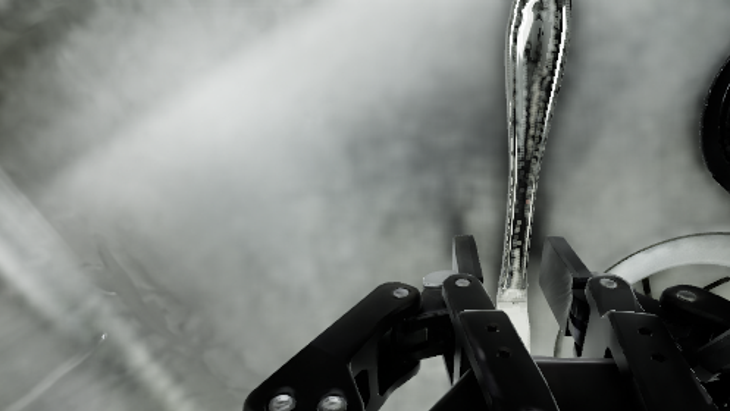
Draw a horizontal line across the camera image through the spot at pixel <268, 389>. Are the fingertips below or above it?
Above
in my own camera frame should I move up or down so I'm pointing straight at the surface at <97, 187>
Up
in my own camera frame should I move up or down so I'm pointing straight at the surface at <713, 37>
Up
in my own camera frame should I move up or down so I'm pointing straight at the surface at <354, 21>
Up
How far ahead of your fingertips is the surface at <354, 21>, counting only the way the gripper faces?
1.2 cm
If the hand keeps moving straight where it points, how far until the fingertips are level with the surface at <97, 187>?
1.1 cm
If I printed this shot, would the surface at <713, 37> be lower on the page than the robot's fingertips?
No
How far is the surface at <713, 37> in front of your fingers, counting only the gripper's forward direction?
1.0 cm
